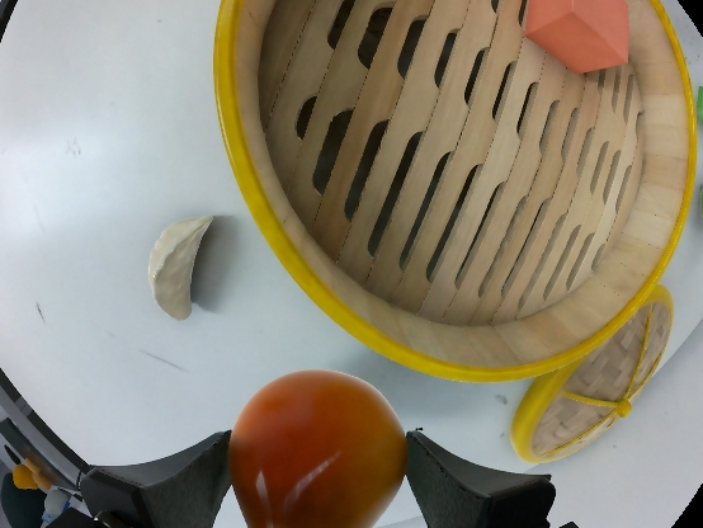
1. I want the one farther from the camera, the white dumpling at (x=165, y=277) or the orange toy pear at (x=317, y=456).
The white dumpling
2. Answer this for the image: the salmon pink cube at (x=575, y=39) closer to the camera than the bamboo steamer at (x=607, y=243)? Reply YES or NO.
YES
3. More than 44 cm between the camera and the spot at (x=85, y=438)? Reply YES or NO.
NO
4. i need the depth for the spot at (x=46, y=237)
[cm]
About 12.9 cm
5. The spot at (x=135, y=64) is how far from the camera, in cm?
About 10.1 cm
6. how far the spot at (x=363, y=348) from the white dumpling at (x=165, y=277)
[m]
About 0.114 m
